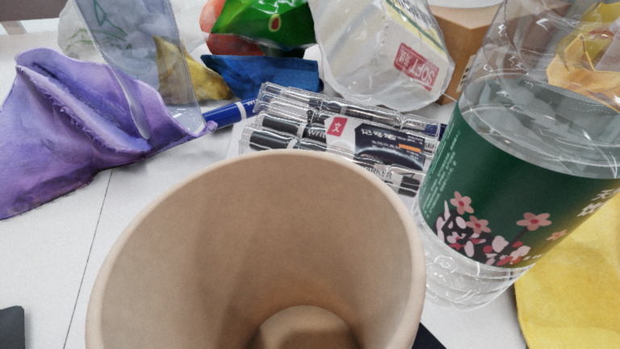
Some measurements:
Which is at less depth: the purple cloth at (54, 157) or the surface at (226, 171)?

The surface at (226, 171).

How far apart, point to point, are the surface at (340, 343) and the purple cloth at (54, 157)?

271 millimetres.

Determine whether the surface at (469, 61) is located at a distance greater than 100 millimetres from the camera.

Yes.

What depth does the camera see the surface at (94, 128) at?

215 millimetres.

